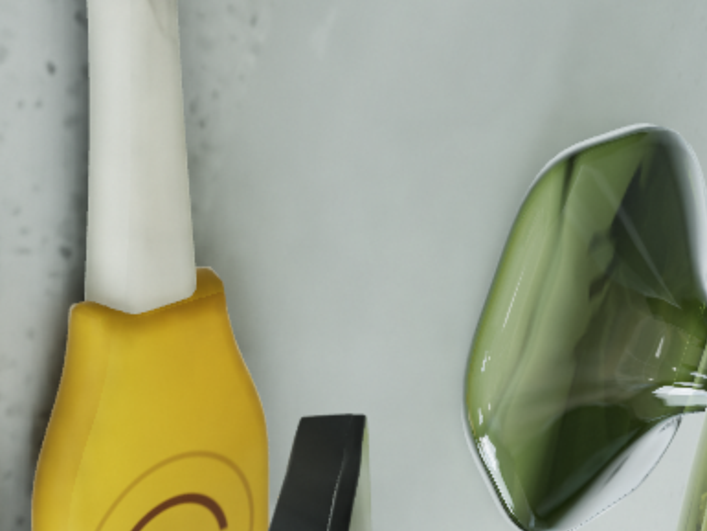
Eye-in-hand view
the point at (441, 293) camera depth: 13.7 inches
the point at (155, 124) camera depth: 9.8 inches
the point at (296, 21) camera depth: 11.5 inches
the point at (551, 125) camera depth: 14.4 inches
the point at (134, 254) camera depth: 10.0 inches
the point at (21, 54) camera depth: 9.7 inches
